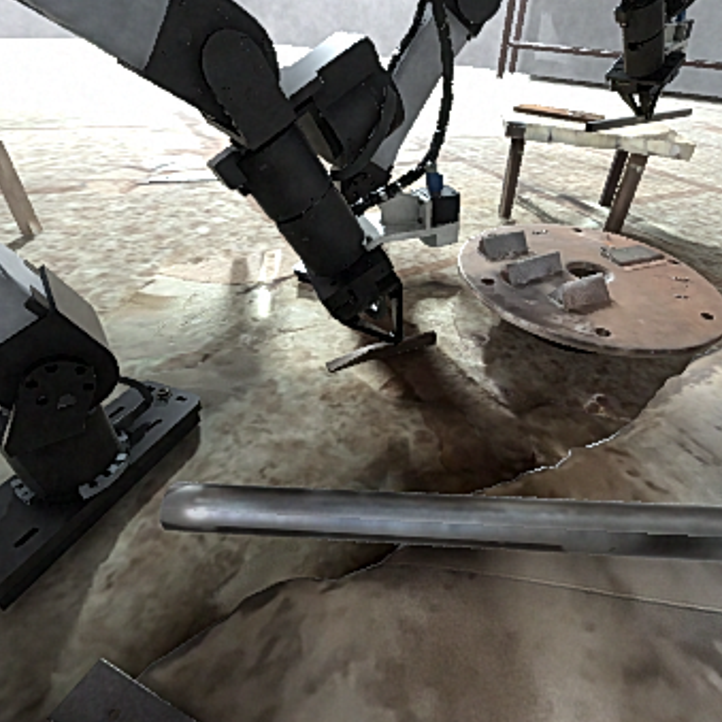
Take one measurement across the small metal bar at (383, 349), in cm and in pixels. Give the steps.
Physical size ≈ 13.6 cm
Edge pixels: (326, 366), (436, 335)
Size in the image = √((436 - 326)² + (366 - 335)²) = 114 px
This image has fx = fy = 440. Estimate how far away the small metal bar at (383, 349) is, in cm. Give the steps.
Distance from the camera = focal length × physical size / size in the image = 440 × 13.6 / 114 = 52.5 cm
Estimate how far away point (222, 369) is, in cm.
47.9
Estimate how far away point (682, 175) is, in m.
1.344
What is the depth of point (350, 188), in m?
0.602
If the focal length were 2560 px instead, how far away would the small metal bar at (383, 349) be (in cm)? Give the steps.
Distance from the camera = focal length × physical size / size in the image = 2560 × 13.6 / 114 = 305.4 cm
